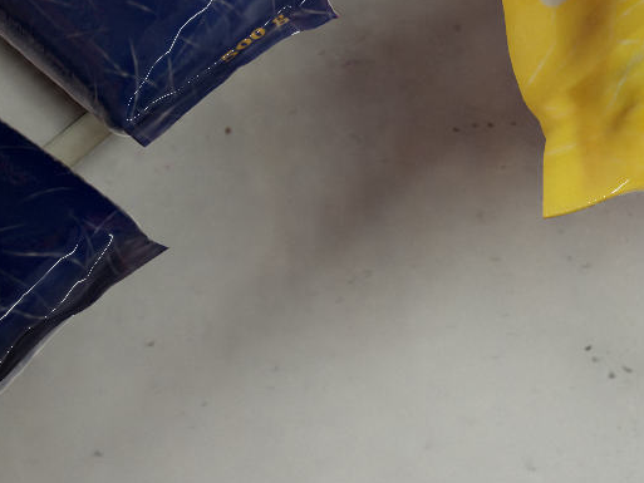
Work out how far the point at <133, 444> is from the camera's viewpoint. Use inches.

roughly 15.9 in

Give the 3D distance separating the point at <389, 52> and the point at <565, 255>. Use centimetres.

roughly 9.7 cm

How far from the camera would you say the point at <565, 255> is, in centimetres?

roughly 42.7 cm

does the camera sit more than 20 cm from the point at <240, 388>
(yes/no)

yes

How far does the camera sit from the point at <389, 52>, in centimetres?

roughly 47.2 cm

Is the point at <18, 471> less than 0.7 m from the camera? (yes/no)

yes

